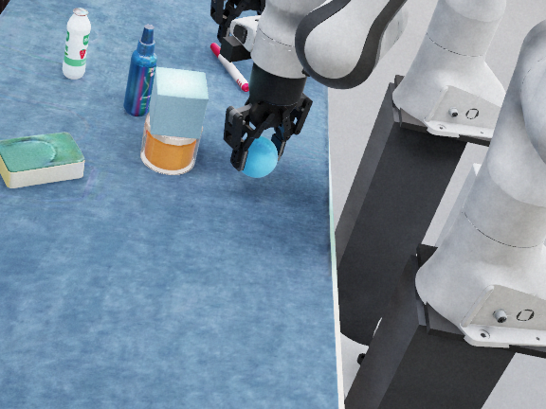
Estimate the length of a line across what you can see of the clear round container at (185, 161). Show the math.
True span ≈ 8.1 cm
Opposite edges: (141, 148), (195, 160)
Span in pixels = √((195 - 141)² + (160 - 148)²) = 55 px
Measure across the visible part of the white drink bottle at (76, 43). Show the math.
True span ≈ 11.9 cm
Opposite edges: (72, 79), (81, 7)
Span in pixels = √((81 - 72)² + (79 - 7)²) = 73 px
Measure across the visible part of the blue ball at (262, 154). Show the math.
True span ≈ 5.9 cm
Opposite edges: (256, 177), (268, 138)
Span in pixels = √((268 - 256)² + (177 - 138)²) = 41 px
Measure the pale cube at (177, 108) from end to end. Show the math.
True span ≈ 9.6 cm
Opposite edges: (175, 136), (182, 70)
Span in pixels = √((182 - 175)² + (136 - 70)²) = 66 px
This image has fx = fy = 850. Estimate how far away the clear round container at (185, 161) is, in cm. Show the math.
Depth = focal length · true span / span in pixels = 850 · 8.1 / 55 = 125.2 cm
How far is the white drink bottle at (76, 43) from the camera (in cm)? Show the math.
Depth = focal length · true span / span in pixels = 850 · 11.9 / 73 = 138.6 cm
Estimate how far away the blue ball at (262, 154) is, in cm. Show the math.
Depth = focal length · true span / span in pixels = 850 · 5.9 / 41 = 122.3 cm
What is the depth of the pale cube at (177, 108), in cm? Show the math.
Depth = focal length · true span / span in pixels = 850 · 9.6 / 66 = 123.6 cm
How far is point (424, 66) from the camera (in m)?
1.479
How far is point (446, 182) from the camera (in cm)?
158.0
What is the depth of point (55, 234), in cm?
109.5
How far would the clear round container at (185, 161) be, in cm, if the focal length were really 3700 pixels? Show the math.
Depth = focal length · true span / span in pixels = 3700 · 8.1 / 55 = 544.9 cm
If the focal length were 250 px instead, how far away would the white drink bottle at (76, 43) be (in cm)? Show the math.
Depth = focal length · true span / span in pixels = 250 · 11.9 / 73 = 40.8 cm
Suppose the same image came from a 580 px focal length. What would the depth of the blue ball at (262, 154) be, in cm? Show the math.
Depth = focal length · true span / span in pixels = 580 · 5.9 / 41 = 83.5 cm
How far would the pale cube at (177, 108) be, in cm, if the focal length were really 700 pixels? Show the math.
Depth = focal length · true span / span in pixels = 700 · 9.6 / 66 = 101.8 cm
